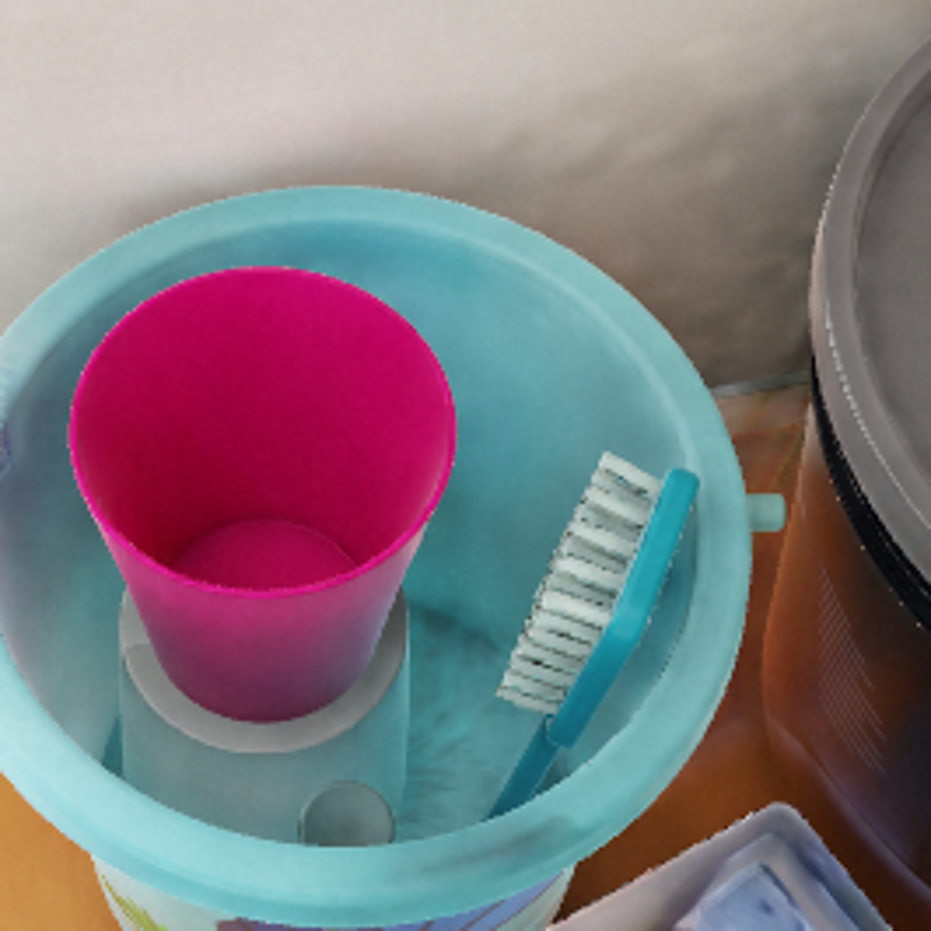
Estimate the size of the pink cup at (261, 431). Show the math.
Physical size ≈ 10.5 cm
Edge pixels: (192, 279), (367, 661)
Apparent size = sqrt((367 - 192)^2 + (661 - 279)^2) = 420 px
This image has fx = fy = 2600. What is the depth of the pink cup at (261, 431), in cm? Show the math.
Depth = focal length * physical size / apparent size = 2600 * 10.5 / 420 = 65.0 cm
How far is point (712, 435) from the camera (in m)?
0.629
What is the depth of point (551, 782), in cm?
76.4
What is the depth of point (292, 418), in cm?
66.4
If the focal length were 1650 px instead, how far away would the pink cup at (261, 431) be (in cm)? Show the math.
Depth = focal length * physical size / apparent size = 1650 * 10.5 / 420 = 41.2 cm
